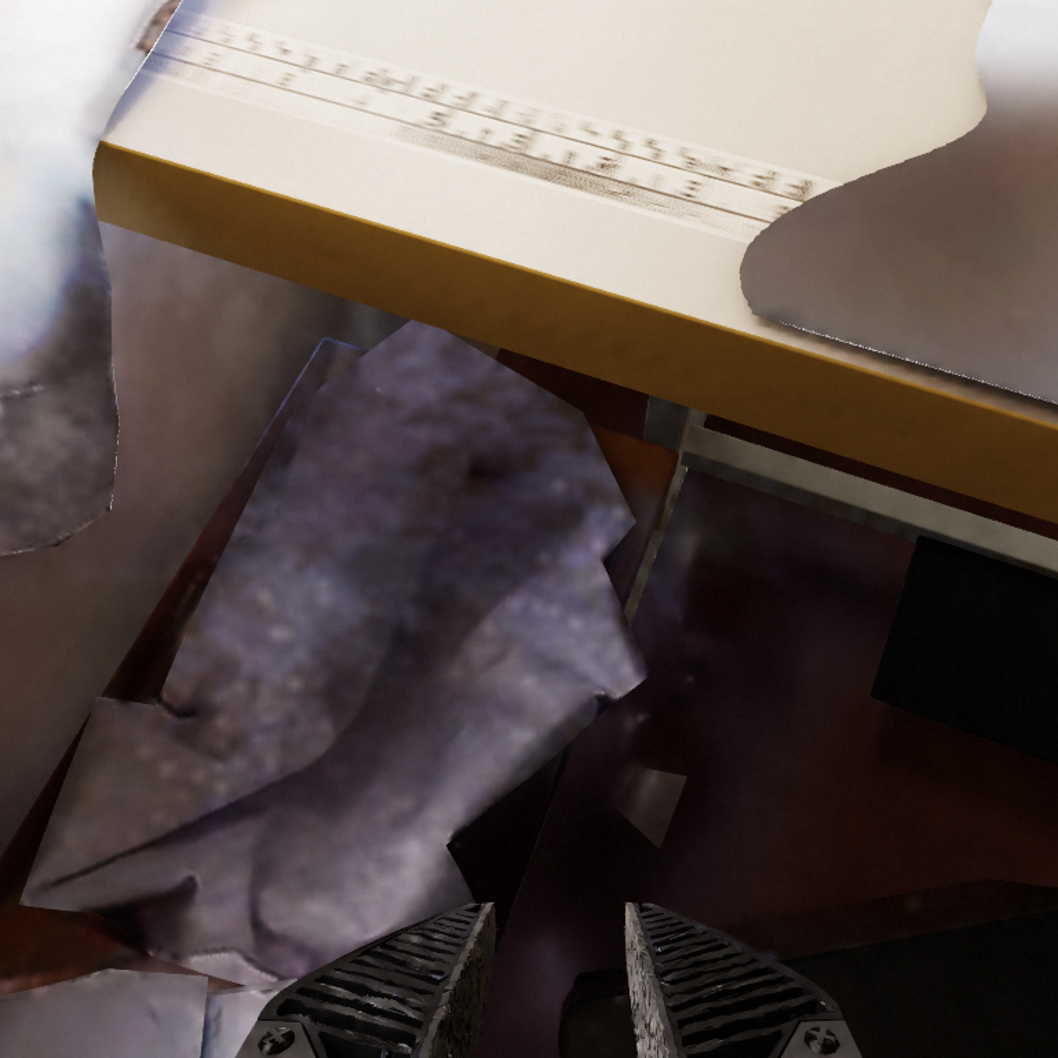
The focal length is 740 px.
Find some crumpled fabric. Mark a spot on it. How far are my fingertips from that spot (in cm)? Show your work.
Where the fingertips would meet: pixel (560, 923), depth ~ 15.4 cm
Crumpled fabric: pixel (248, 858), depth ~ 42.4 cm
Ahead = object depth - fingertip depth = 42.4 - 15.4 = 27.0 cm
Right of the fingertips ~ -18.7 cm
Down from the fingertips ~ 10.7 cm
Total distance = sqrt(ahead**2 + right**2 + down**2) = sqrt(27.0**2 + (-18.7)**2 + 10.7**2) = 34.5 cm
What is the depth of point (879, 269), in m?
0.19
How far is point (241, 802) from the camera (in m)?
0.43
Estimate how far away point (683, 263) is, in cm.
19.4
